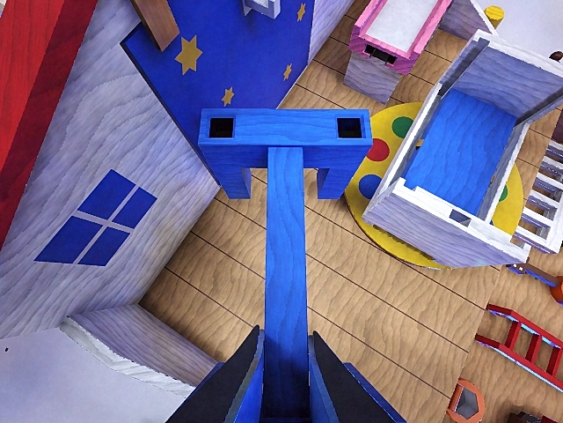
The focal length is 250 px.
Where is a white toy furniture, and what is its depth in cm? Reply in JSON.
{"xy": [380, 77], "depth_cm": 19.0}
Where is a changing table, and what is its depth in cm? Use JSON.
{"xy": [391, 30], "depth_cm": 17.0}
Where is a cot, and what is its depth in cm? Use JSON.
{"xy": [507, 92], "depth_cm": 15.8}
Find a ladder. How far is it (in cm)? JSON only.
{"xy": [523, 322], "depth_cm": 19.2}
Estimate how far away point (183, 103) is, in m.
0.111
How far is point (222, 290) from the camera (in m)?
0.174
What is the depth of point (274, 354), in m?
0.079
